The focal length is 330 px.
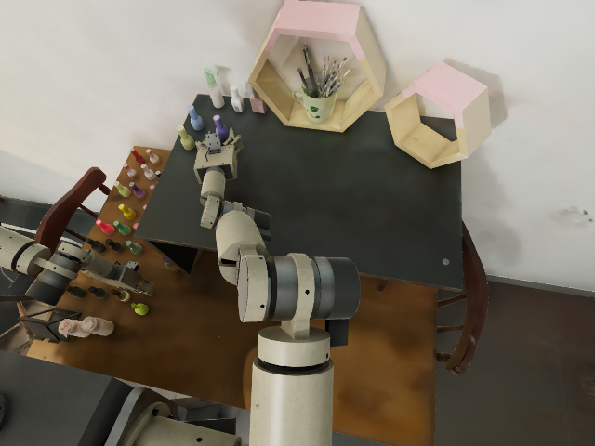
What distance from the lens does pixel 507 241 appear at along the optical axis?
1362 mm

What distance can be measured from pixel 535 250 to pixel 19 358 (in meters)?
1.665

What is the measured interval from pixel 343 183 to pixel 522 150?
0.543 metres

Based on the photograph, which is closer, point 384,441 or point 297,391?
point 297,391

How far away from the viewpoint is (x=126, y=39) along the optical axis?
33.56 inches

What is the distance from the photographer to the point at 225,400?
0.873 m

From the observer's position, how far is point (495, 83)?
0.756m

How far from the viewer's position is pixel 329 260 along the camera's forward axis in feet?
1.336

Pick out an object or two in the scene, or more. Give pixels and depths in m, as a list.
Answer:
- large hexagonal shelf [357, 35]: 0.628 m
- small hexagon shelf [471, 117]: 0.650 m
- green mug [323, 113]: 0.820 m
- wooden chair [94, 180]: 1.162 m

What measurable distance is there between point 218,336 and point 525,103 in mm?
996

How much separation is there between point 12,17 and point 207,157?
0.694 meters

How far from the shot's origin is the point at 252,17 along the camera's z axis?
732 mm

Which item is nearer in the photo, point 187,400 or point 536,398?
point 187,400

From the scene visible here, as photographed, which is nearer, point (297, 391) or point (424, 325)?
point (297, 391)

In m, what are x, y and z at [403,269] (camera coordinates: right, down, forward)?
(0.221, 0.098, 0.689)

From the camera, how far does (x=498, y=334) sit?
1.617 m

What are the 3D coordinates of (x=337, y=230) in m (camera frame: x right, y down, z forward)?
(0.090, 0.018, 0.737)

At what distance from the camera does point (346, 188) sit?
0.785 metres
